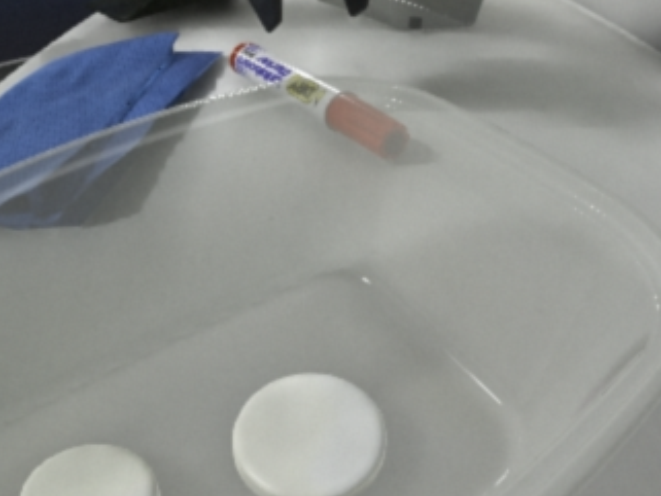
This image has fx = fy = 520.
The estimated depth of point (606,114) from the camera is 27.0 cm.
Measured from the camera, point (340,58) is 31.5 cm away.
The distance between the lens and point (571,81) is 31.1 cm.
